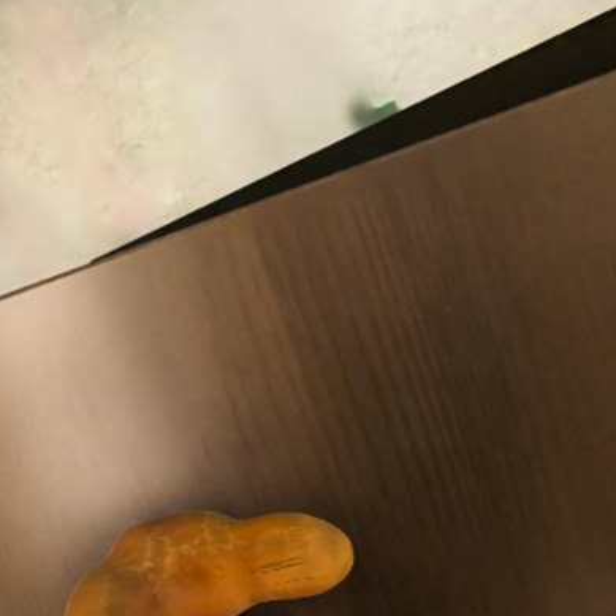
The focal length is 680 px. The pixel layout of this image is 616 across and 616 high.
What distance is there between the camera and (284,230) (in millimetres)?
156

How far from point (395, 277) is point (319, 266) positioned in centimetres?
1.7

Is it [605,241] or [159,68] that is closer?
[605,241]

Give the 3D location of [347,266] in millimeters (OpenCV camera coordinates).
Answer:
(8, -9, 158)

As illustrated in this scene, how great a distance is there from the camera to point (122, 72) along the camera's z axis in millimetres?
826

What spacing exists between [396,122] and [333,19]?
1.585ft

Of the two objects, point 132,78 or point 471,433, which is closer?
point 471,433

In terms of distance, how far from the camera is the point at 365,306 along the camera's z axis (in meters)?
0.160

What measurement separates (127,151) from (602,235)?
2.471ft

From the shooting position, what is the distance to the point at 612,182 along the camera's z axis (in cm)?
16.4

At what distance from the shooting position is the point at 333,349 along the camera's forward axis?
6.29 inches

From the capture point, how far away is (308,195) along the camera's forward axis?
156 millimetres

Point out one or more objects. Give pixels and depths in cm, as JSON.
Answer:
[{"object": "orange toy", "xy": [160, 612], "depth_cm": 12.9}]

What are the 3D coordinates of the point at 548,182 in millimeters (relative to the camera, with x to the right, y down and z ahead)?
(52, -28, 162)

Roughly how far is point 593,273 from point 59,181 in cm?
77.8

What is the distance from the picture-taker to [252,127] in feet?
2.794

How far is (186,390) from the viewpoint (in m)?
0.157
